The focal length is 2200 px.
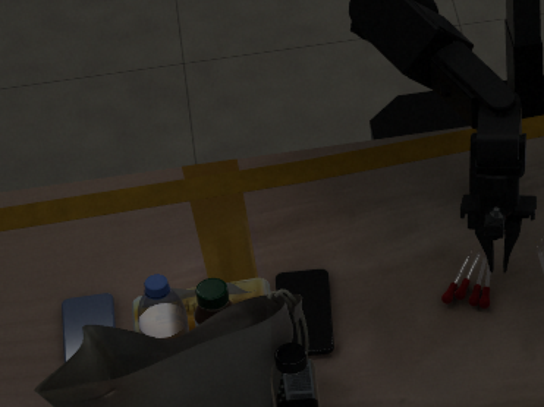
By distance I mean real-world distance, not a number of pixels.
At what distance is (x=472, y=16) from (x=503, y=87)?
5.763 ft

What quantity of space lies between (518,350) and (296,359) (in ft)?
1.223

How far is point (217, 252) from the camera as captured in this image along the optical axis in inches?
125.41

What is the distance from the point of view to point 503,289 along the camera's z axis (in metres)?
3.074

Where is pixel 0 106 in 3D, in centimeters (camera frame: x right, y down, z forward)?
(-57.5, -20.7, 467.2)

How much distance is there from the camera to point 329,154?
10.903 feet

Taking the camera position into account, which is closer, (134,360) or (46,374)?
(134,360)

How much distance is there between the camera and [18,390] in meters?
3.020

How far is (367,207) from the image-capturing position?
3.227m

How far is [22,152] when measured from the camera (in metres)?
4.551

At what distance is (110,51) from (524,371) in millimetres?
2025

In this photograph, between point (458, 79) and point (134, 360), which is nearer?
point (134, 360)

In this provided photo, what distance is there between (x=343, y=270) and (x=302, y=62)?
1.603 meters

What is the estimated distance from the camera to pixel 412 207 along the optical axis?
3.218m

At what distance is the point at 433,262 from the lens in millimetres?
3127

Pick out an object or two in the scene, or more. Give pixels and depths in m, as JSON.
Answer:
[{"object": "bottle", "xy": [295, 394], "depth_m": 2.785}, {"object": "tote bag", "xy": [207, 398], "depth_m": 2.799}]

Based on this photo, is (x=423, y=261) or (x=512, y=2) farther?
(x=512, y=2)

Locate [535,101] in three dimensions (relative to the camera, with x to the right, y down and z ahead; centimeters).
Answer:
(45.5, -17.6, 377.9)
